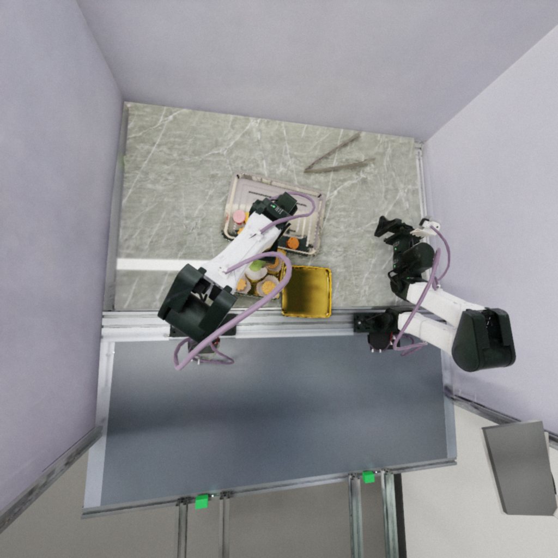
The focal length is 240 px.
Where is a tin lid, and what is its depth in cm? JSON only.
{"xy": [308, 297], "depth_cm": 85.3}
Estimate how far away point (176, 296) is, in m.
0.363
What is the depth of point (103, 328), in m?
0.726
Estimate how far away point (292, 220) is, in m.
0.878
